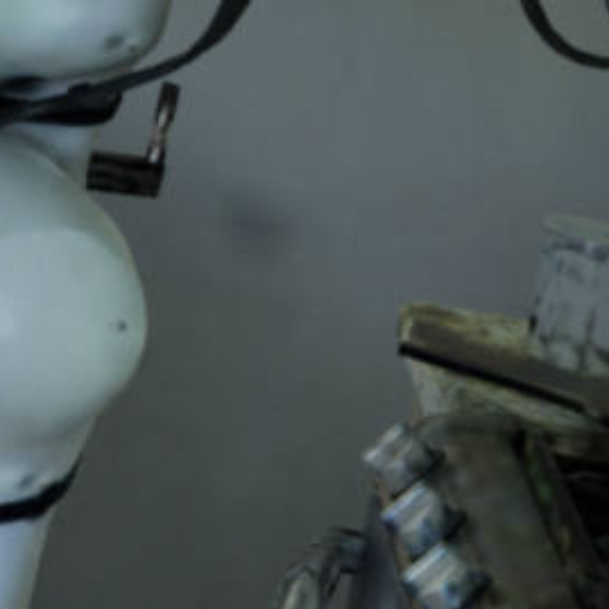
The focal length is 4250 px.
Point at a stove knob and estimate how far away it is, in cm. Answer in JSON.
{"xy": [435, 587], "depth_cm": 268.7}
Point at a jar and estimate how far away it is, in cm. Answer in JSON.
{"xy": [569, 272], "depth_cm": 331.8}
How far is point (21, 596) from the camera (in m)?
1.92
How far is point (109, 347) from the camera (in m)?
1.80
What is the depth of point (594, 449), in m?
3.06
